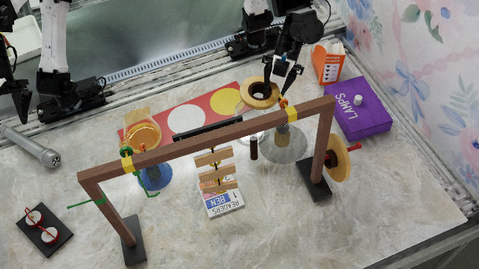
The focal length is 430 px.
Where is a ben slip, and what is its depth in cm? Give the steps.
Location: (224, 198)
Edge pixels: (206, 205), (228, 197)
Size in the image = √((228 − 206)² + (205 − 197)²) = 23 px
Actual size ≈ 6.0 cm
Depth = focal length × actual size ÷ size in the image = 430 × 6.0 ÷ 23 = 112.2 cm
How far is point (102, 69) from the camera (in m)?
1.39
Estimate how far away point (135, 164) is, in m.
0.77
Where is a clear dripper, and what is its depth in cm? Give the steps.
Location: (281, 146)
Edge pixels: (260, 152), (306, 137)
Size in the image = √((306 − 260)² + (152 − 137)²) = 48 px
Actual size ≈ 11.0 cm
Depth = focal length × actual size ÷ size in the image = 430 × 11.0 ÷ 48 = 98.5 cm
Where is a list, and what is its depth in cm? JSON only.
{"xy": [235, 202], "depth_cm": 108.1}
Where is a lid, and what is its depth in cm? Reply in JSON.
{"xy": [364, 106], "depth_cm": 118.1}
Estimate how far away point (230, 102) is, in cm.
127.3
